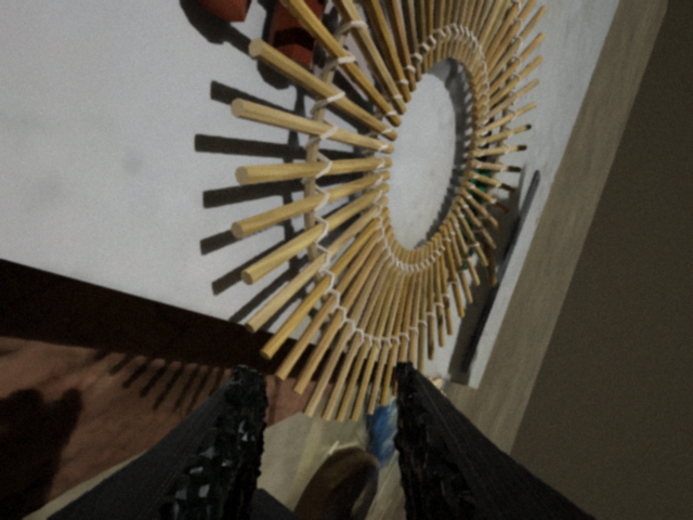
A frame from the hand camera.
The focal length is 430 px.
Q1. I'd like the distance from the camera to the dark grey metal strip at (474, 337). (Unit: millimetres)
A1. Approximately 489 millimeters.

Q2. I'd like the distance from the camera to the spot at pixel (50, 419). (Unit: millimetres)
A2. Approximately 282 millimeters.

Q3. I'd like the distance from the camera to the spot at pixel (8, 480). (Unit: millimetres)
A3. Approximately 274 millimeters.

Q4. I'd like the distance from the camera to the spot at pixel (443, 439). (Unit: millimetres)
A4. Approximately 62 millimeters.

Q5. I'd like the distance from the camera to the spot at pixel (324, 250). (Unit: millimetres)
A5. Approximately 184 millimeters.

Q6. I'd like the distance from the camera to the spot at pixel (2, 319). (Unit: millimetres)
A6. Approximately 242 millimeters.

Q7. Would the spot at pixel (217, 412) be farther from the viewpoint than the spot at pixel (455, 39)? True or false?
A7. False.

